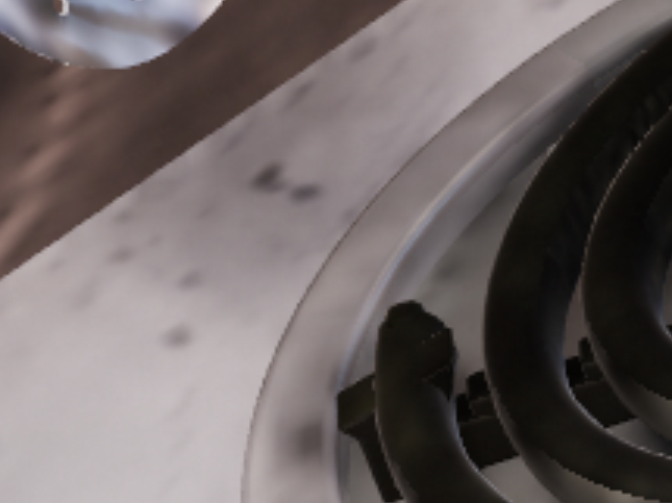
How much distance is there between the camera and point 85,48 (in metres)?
0.69

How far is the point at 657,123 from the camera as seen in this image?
725 millimetres

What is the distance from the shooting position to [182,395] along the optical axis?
2.469 feet

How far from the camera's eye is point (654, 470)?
683 mm

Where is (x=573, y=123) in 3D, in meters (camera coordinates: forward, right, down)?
(0.731, 0.022, -0.012)

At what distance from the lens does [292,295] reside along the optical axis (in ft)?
2.49

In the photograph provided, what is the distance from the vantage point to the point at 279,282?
762mm

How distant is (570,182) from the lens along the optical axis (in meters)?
0.72

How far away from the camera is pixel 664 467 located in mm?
683

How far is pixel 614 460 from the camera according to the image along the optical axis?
68.6 centimetres
